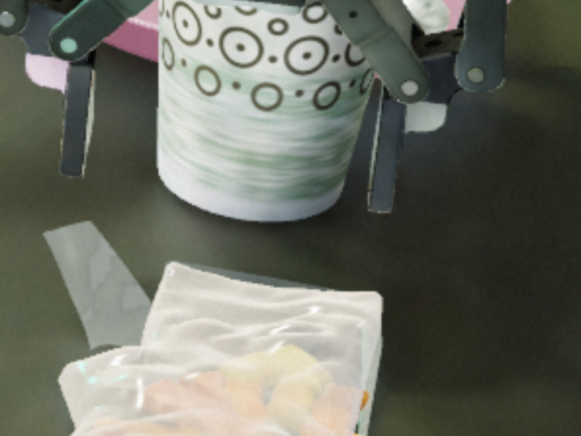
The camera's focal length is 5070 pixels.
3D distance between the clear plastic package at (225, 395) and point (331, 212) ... 0.16 m.
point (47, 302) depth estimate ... 1.52 m.
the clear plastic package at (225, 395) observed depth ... 1.45 m.
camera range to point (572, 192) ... 1.63 m.
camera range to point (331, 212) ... 1.60 m.
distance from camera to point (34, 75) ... 1.46 m.
